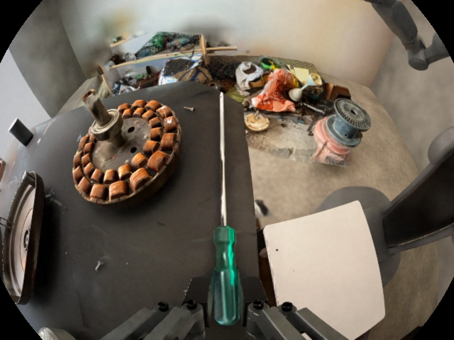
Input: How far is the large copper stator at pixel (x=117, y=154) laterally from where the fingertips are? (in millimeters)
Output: left by 116 millimeters
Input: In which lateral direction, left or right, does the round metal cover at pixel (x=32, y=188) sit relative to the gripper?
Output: left
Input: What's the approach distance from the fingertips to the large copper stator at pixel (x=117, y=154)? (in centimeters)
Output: 2.1 centimeters
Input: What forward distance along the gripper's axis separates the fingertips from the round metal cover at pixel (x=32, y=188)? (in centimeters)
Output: 2.5 centimeters
